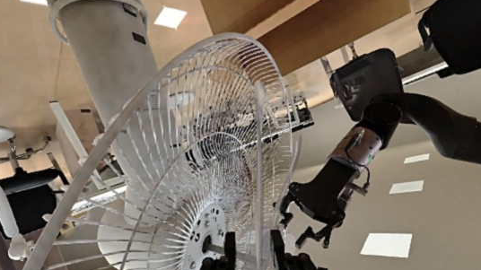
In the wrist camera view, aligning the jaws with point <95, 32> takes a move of 148 mm left and 161 mm up.
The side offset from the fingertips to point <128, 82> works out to 120 mm left.
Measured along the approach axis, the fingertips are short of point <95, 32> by 103 mm.
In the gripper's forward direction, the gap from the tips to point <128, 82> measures 95 mm.
